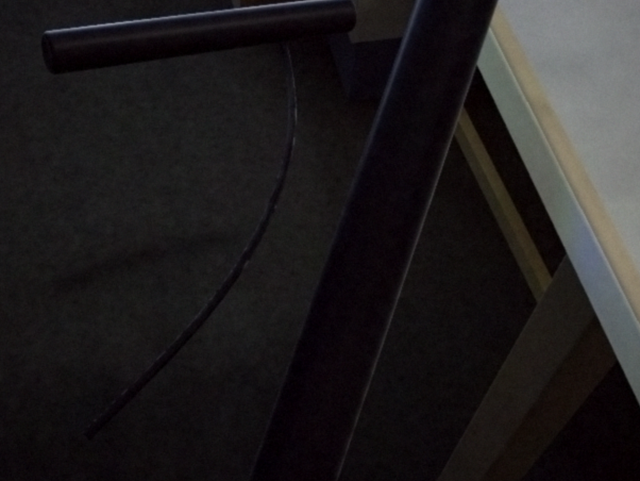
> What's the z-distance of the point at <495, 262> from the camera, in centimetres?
128 centimetres
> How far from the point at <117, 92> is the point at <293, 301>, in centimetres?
47 centimetres
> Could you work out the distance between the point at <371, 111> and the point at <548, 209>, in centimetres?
101 centimetres
